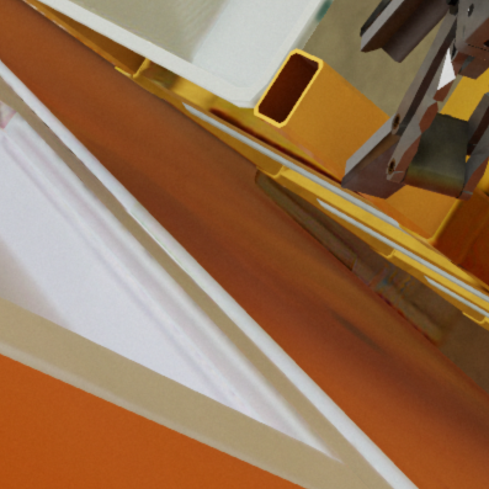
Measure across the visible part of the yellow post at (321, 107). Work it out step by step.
Physical span ≈ 3.6 cm
Edge pixels: (294, 145), (344, 78)
Apparent span = sqrt((344 - 294)^2 + (145 - 78)^2) = 84 px
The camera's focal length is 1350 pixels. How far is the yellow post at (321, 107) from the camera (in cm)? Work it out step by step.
Depth = focal length * physical span / apparent span = 1350 * 3.6 / 84 = 57.9 cm
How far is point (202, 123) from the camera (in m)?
0.886
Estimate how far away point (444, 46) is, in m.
0.472
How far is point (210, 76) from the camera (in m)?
0.611
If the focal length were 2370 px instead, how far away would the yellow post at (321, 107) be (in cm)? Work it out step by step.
Depth = focal length * physical span / apparent span = 2370 * 3.6 / 84 = 101.6 cm
